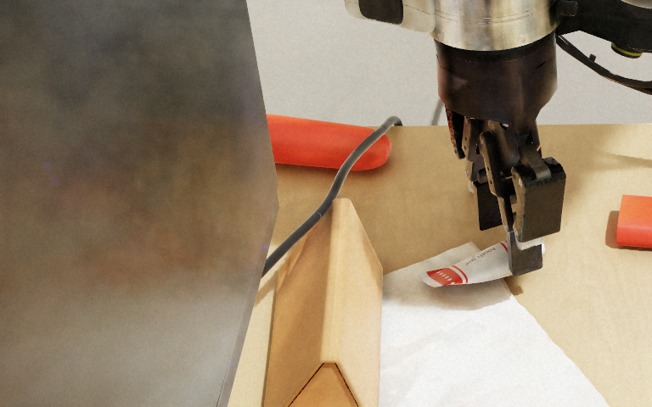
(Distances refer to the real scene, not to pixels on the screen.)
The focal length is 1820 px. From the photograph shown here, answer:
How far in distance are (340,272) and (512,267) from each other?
0.12 meters

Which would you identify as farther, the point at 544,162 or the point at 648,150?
the point at 648,150

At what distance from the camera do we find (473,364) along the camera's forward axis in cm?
115.6

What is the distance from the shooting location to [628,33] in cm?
107.7

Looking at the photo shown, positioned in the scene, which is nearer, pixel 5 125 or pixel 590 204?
pixel 5 125

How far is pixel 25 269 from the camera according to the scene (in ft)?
2.05

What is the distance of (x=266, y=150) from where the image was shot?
99.7 cm

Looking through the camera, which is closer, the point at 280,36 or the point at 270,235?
the point at 270,235

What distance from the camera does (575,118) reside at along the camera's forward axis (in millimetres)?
2270

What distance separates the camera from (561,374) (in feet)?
3.74

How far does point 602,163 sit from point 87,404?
2.309ft

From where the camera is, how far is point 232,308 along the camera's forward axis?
0.92 meters

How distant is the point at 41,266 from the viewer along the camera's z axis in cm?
64.0

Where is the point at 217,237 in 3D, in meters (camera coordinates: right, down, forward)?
(-0.053, 0.017, 0.888)

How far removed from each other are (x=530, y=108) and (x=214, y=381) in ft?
1.06

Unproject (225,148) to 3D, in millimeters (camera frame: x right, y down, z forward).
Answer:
(-50, -27, 905)

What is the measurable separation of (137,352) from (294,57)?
4.999 feet
